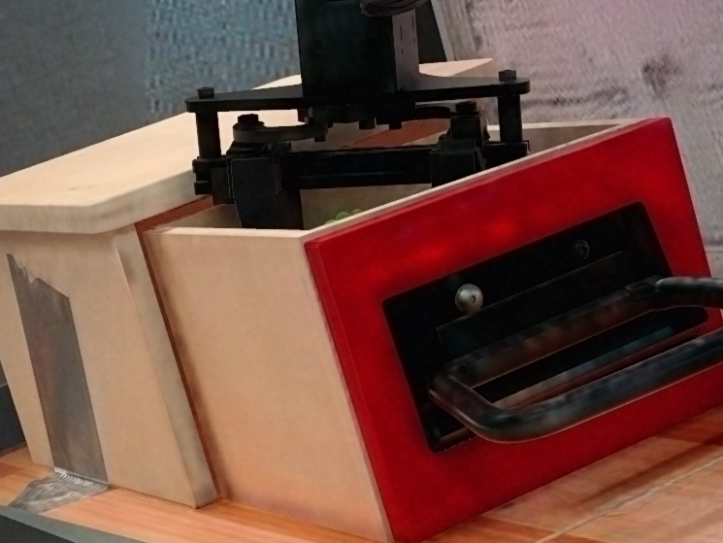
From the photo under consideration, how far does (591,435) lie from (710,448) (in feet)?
0.115

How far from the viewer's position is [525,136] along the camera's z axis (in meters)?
0.773

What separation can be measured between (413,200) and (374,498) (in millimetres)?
82

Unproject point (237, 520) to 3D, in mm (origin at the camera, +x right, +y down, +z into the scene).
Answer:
(-37, 75, 752)

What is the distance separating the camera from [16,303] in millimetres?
856

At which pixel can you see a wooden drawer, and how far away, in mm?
(423, 388), 674 mm

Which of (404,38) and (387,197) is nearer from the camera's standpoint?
(404,38)

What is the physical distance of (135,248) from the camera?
761 mm

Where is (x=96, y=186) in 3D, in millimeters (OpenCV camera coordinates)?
(-84, -27, 792)

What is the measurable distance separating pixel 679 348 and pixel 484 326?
0.060m

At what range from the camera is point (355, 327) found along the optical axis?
666 mm

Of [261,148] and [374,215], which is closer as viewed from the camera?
[374,215]

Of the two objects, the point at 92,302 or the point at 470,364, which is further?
the point at 92,302

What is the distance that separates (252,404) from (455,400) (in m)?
0.106

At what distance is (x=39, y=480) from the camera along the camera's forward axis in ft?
2.869

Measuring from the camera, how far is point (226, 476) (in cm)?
77.3

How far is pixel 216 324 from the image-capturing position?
738 mm

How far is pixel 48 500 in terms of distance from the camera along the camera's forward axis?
84.2 cm
